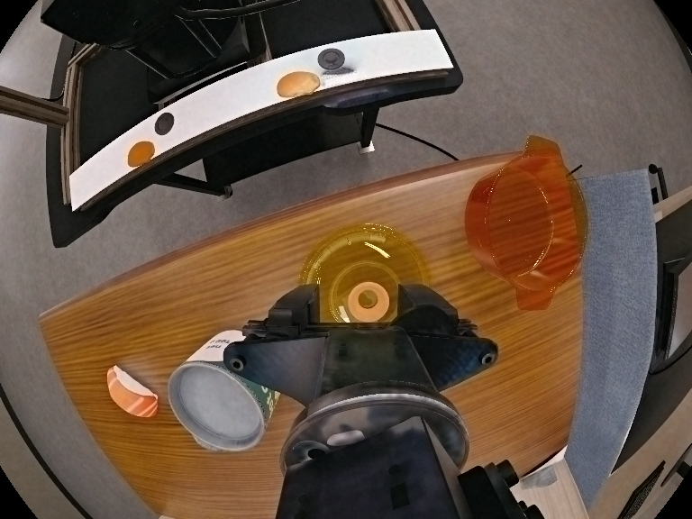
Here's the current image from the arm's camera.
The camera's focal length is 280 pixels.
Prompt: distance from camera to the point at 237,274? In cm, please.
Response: 17.9 centimeters, roughly.

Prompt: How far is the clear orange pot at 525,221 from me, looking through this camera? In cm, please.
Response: It's 16.9 centimeters away.

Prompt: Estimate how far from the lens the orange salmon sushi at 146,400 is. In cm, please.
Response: It's 18.1 centimeters away.

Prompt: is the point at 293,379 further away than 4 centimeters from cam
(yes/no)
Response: Yes.

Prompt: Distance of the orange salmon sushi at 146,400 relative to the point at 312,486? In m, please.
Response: My estimate is 0.242 meters.

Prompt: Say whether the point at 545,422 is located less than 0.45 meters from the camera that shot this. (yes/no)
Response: Yes.

